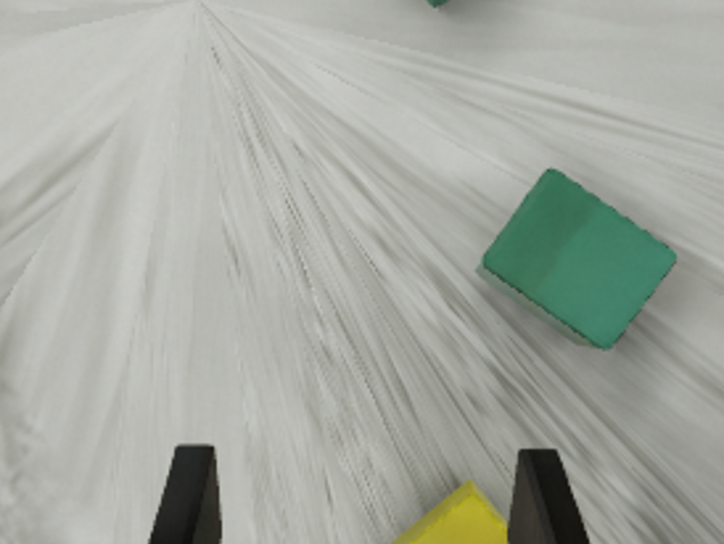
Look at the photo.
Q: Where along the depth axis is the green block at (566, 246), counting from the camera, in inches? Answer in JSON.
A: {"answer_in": 8.6}
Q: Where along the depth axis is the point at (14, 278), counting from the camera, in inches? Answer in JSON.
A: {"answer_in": 10.7}
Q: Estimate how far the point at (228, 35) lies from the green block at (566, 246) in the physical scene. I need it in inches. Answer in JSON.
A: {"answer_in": 4.7}
